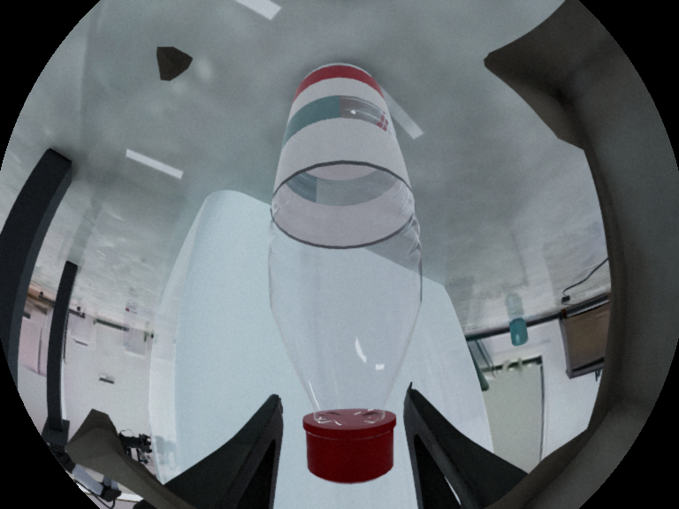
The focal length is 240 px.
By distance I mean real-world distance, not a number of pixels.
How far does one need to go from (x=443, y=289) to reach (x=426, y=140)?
1.573 ft

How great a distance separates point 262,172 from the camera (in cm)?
23.4

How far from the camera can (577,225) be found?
0.315 metres

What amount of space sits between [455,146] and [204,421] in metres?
0.312

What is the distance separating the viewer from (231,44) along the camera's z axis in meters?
0.110

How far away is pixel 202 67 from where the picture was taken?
121mm

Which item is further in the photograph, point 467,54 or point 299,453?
point 299,453

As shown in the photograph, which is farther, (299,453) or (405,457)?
(405,457)

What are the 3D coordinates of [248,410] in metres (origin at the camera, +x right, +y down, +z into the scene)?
(-0.067, 0.115, 0.143)

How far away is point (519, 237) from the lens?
363 millimetres

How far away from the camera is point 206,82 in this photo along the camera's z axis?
133 mm

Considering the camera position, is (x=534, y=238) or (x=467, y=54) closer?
(x=467, y=54)

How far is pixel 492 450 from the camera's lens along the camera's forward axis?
0.374 m

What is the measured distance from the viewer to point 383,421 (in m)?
0.064

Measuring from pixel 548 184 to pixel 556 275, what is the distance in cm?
62.8

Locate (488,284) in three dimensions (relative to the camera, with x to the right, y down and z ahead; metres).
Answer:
(0.443, 0.088, 0.619)

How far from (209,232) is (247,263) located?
50mm
